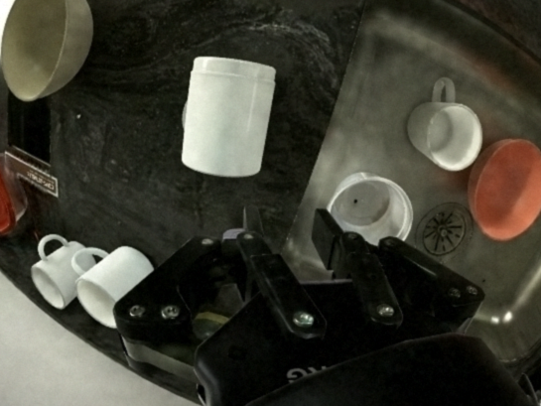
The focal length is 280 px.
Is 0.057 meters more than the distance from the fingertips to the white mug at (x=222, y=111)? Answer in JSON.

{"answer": false}

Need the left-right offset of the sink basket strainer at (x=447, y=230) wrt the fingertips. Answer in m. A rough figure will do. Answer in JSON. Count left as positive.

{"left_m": -0.33}

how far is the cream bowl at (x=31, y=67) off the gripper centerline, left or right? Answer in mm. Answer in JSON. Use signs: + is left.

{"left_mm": 301}

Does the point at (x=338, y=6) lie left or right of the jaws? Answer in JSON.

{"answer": "right"}

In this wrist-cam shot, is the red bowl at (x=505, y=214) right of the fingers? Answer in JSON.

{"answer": true}

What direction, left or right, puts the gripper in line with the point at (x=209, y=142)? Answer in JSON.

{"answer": "left"}

